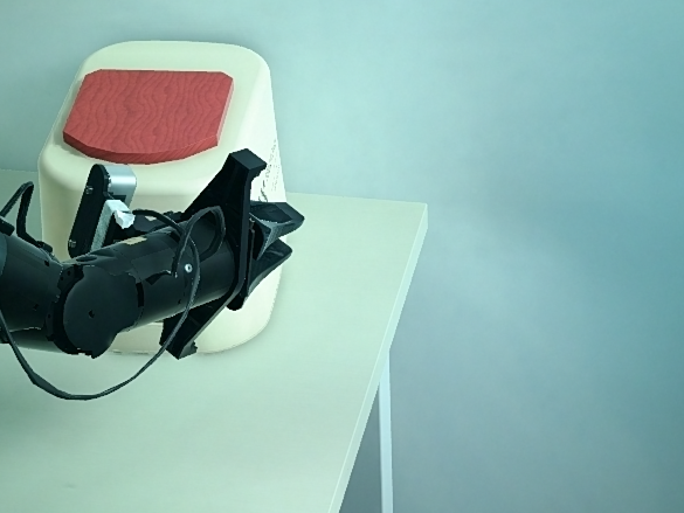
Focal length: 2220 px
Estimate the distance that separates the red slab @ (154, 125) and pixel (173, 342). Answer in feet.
0.7
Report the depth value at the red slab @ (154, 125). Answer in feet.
5.5
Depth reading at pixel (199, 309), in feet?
5.0
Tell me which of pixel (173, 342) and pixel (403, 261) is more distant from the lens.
pixel (403, 261)
